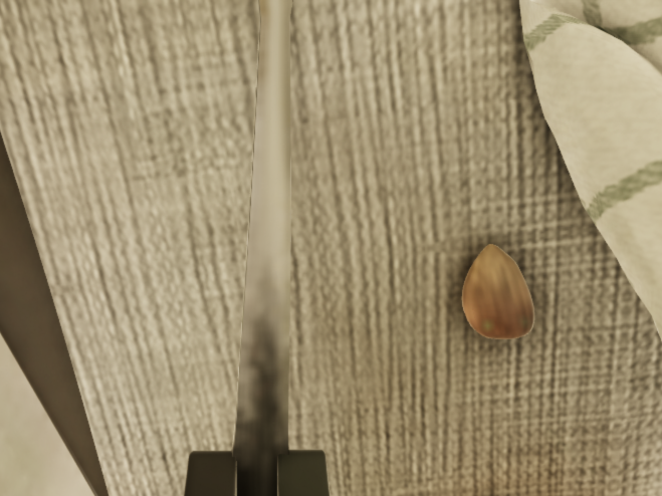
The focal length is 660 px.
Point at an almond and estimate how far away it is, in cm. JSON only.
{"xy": [487, 311], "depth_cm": 15.0}
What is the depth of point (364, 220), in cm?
15.1
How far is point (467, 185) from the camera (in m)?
0.148
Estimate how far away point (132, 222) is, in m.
0.152
